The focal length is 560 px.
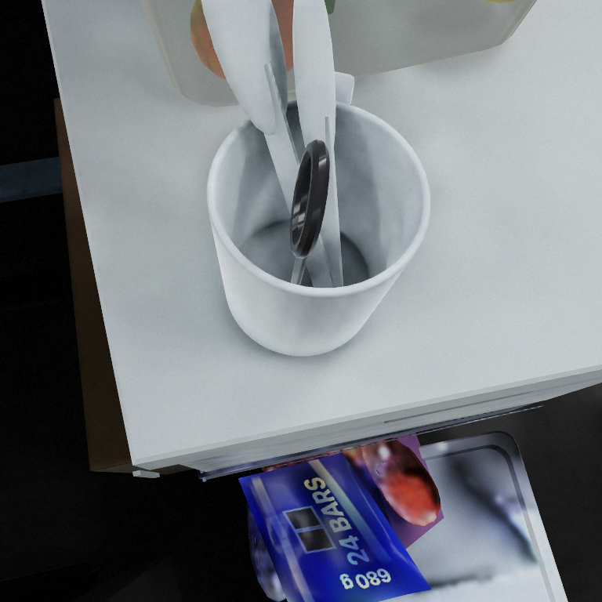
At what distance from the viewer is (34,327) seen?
1270 mm

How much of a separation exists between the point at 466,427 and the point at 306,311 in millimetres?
1160

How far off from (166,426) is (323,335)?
0.254 feet

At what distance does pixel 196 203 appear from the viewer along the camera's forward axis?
0.27 meters

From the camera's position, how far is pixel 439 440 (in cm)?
123.9

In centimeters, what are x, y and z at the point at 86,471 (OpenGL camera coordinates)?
(-45.1, -35.9, -118.3)

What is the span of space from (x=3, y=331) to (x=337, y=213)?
1262mm

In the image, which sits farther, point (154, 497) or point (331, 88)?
point (154, 497)

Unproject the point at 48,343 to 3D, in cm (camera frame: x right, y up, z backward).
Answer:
(-56.6, -9.6, -126.1)

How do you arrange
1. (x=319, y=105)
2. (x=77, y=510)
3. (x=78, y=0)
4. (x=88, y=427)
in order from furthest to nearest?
(x=77, y=510) > (x=88, y=427) > (x=78, y=0) > (x=319, y=105)

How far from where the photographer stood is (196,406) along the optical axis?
23.7 centimetres

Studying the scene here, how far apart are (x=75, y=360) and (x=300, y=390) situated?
1.13 m

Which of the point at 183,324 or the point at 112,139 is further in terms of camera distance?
the point at 112,139

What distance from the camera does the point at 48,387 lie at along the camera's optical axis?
1.23 meters

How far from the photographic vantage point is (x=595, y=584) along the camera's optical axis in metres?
1.17

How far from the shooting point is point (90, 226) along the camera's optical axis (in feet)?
0.85

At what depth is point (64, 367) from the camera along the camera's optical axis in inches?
49.08
